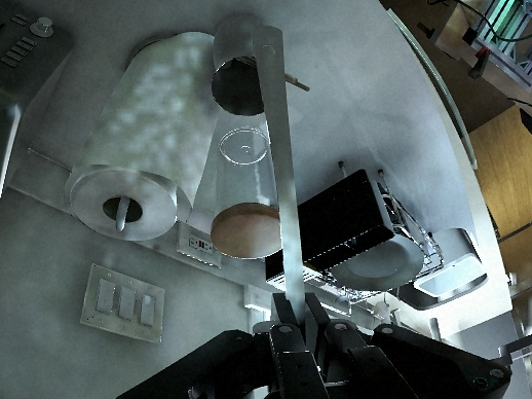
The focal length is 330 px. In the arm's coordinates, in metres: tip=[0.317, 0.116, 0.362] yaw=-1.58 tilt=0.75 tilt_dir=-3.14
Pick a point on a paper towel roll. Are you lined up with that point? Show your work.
Paper towel roll: at (173, 87)
Spot straight below the gripper: (250, 22)
Error right in the image ~ -0.095 m
Error up in the image ~ -0.030 m
Image right, in the arm's axes = (cos(yaw), sin(yaw)) = (cos(-1.58), sin(-1.58)) = (-0.009, -1.000)
Image up, in the arm's axes = (-sin(yaw), cos(yaw)) = (1.000, -0.009)
Move = error right * image right + error up * image up = -0.095 * (-0.009, -1.000) + (-0.030) * (1.000, -0.009) = (-0.029, 0.095) m
Goal = tip + move = (0.317, 0.116) + (-0.029, 0.095) = (0.288, 0.211) m
Length of the move = sqrt((-0.029)**2 + 0.095**2) = 0.099 m
Lined up (within 0.02 m)? 0.099 >= 0.02, so no
